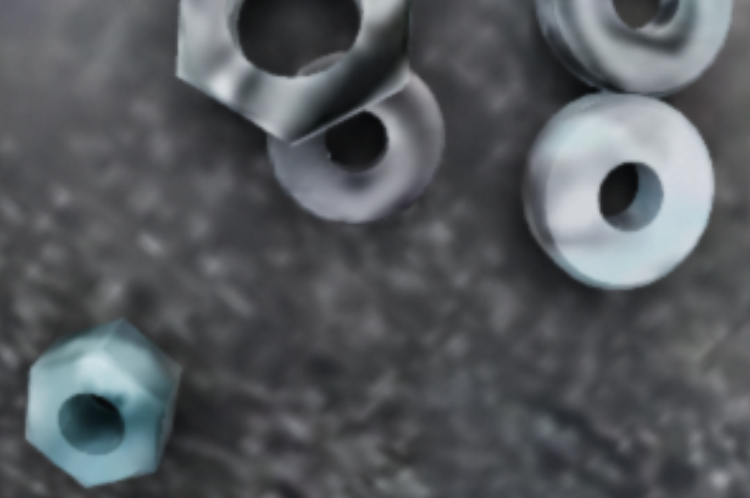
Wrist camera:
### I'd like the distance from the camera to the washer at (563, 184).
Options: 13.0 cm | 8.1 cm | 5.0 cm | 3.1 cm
8.1 cm

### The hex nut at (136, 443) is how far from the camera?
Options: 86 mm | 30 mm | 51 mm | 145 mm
86 mm

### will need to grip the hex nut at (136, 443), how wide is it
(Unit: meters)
0.017 m

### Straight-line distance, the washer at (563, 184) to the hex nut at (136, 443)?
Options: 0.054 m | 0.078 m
0.054 m

